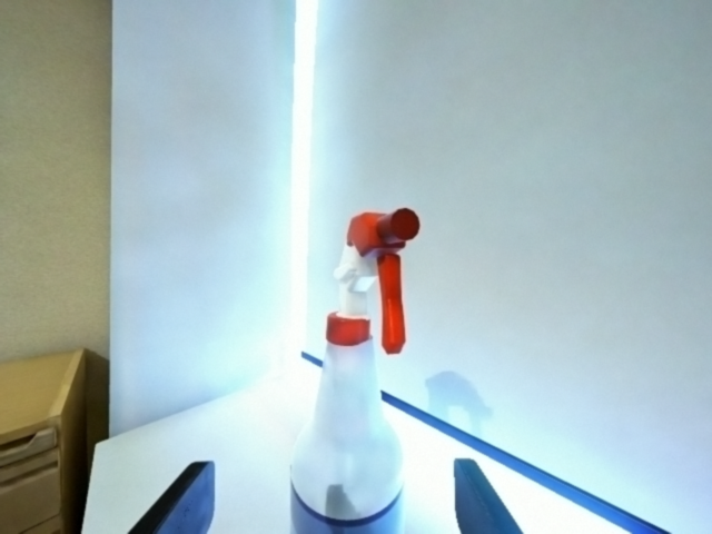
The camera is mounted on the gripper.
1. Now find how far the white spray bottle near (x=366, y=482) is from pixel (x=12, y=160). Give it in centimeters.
135.3 cm.
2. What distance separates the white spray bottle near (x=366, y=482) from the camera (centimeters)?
13.3 cm.
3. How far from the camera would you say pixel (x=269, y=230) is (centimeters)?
54.5 cm.
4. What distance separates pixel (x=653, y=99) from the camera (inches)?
8.1 in.
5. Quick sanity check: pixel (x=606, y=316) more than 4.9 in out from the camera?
Yes.
